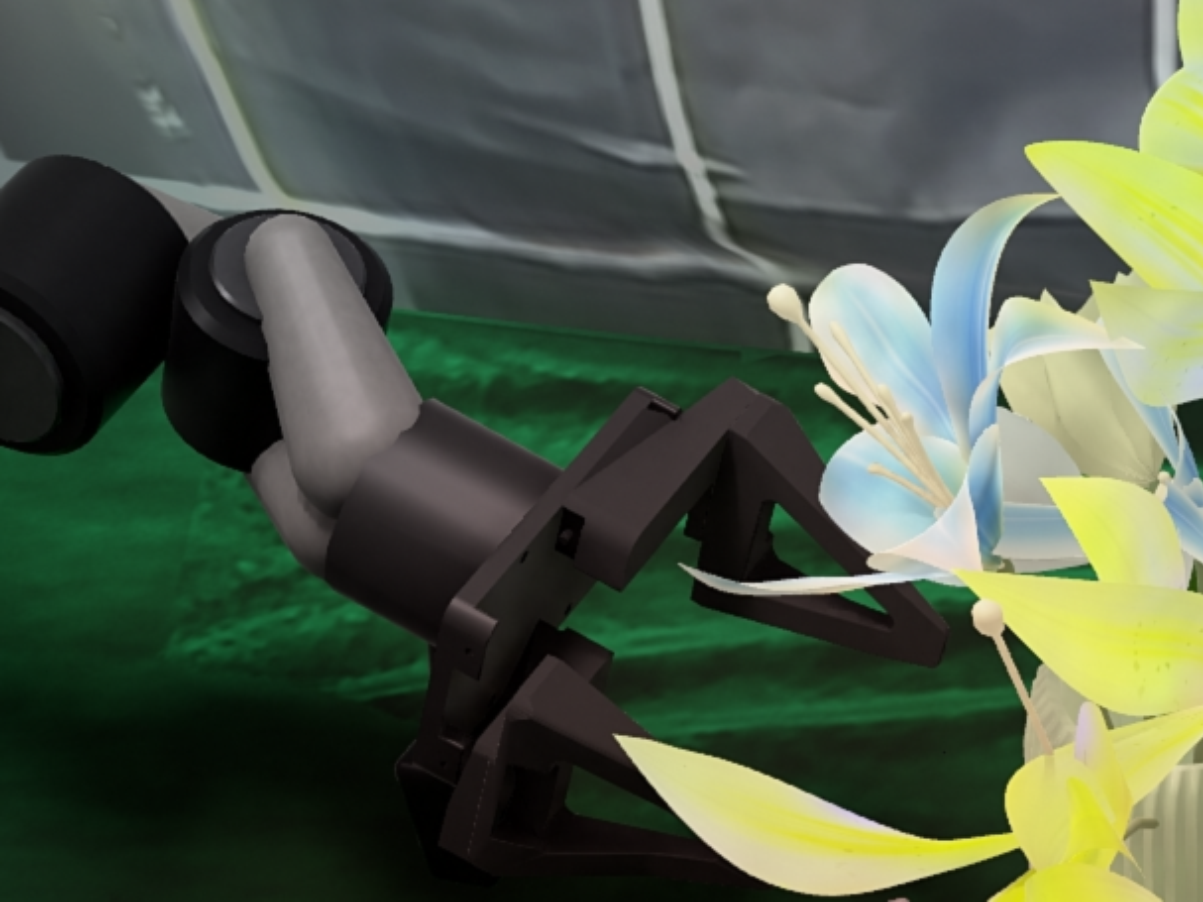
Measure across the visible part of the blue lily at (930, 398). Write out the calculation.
Actual size ≈ 9.7 cm
Edge pixels: (868, 586), (996, 200)
Size in pixels = √((996 − 868)² + (586 − 200)²) = 407 px
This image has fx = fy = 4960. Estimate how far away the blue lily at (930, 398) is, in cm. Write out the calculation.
Distance = focal length × actual size / size in pixels = 4960 × 9.7 / 407 = 118.2 cm
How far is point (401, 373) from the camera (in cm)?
129.9
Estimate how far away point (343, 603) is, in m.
1.52
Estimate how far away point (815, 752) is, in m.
1.45
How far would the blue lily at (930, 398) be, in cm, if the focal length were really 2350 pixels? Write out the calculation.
Distance = focal length × actual size / size in pixels = 2350 × 9.7 / 407 = 56.0 cm
